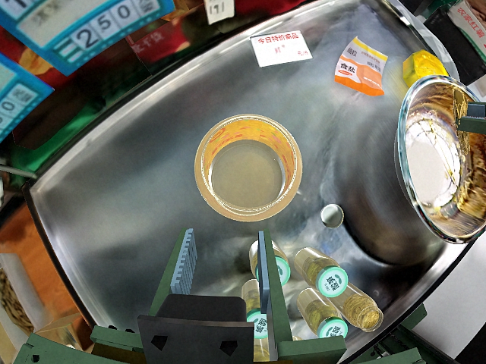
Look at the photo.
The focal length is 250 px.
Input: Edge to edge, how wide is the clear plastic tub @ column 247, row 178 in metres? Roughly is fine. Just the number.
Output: 0.14
